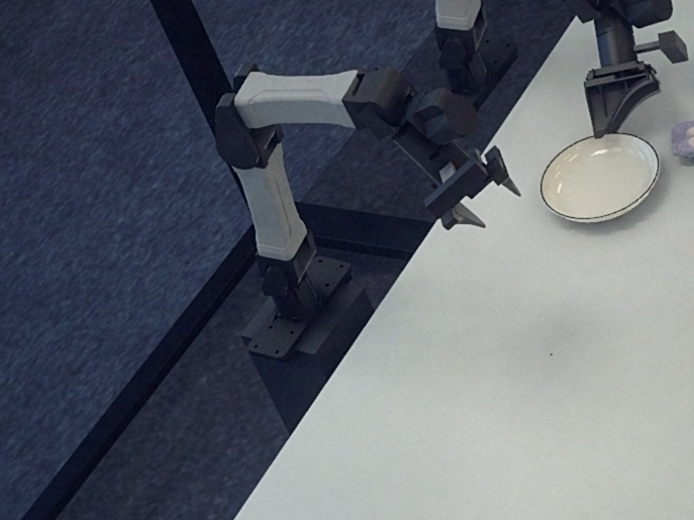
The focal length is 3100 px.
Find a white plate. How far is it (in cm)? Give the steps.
Position in the image: (615, 186)
Endpoints: (545, 204), (655, 149)
Size in pixels = √((655 - 545)² + (204 - 149)²) = 123 px
True size ≈ 18.3 cm
Depth = focal length × true size / size in pixels = 3100 × 18.3 / 123 = 461.2 cm
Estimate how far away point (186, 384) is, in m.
5.736
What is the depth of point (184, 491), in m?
5.543
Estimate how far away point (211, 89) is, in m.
5.590
